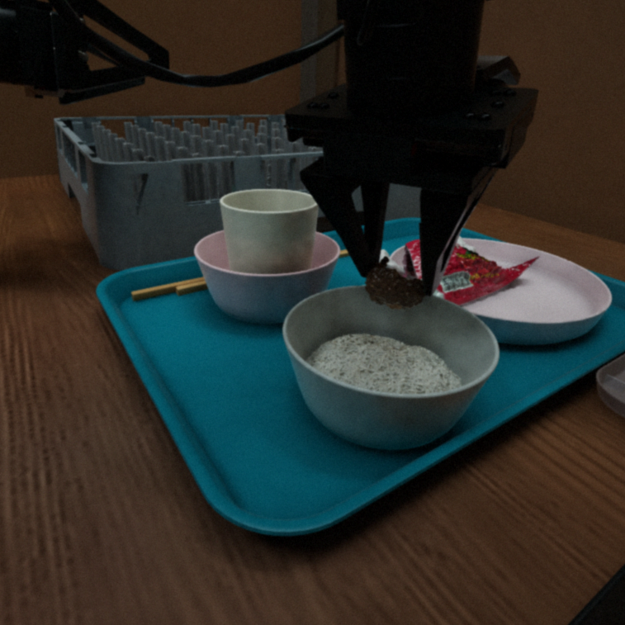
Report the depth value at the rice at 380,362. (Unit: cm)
25.2 centimeters
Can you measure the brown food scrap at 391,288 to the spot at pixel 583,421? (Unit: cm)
14.2 centimeters
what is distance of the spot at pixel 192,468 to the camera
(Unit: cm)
19.6 centimeters
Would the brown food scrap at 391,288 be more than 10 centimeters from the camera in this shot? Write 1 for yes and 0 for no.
1
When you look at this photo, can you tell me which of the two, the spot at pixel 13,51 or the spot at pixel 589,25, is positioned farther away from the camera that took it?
The spot at pixel 589,25
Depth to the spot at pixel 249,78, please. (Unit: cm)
20.9 centimeters
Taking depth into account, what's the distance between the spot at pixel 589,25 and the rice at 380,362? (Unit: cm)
56.9 centimeters
